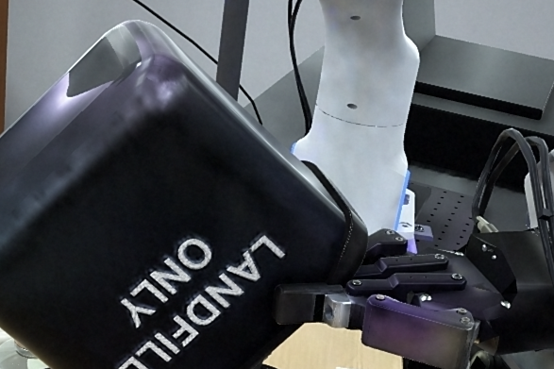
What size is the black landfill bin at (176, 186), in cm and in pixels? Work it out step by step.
Real size ~ 18.9 cm
Opposite edges: (21, 113), (265, 357)
Apparent size = sqrt((265 - 21)**2 + (357 - 113)**2) = 345 px
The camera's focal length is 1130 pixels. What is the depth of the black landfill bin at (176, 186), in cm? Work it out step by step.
Depth = focal length * real size / apparent size = 1130 * 18.9 / 345 = 61.9 cm
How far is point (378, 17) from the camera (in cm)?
122.3
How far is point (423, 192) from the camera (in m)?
1.527
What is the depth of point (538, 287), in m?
0.624
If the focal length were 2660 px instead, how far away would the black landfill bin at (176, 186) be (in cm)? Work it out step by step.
Depth = focal length * real size / apparent size = 2660 * 18.9 / 345 = 145.7 cm
